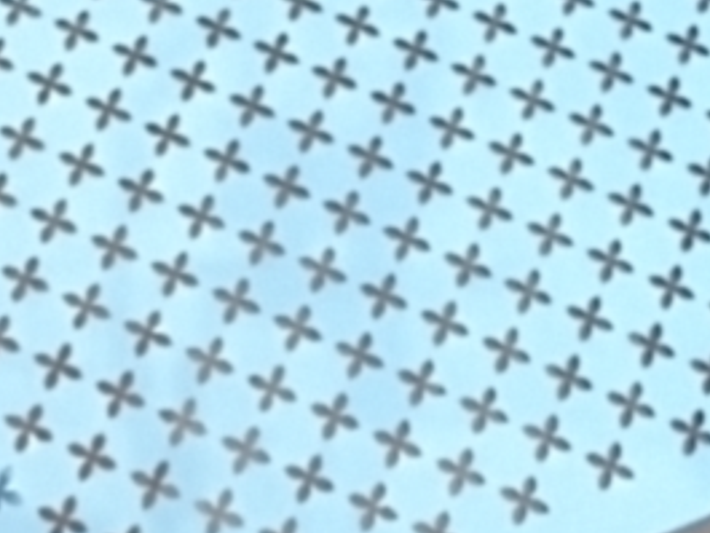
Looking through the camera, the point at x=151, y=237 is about 17.3 centimeters away.
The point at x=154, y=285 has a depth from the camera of 17.1 centimeters.
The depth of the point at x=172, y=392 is 16.7 centimeters.
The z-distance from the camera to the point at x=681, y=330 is 18.5 centimeters.
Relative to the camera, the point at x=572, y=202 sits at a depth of 18.7 centimeters.
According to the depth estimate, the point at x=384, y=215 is 18.0 centimeters from the camera.
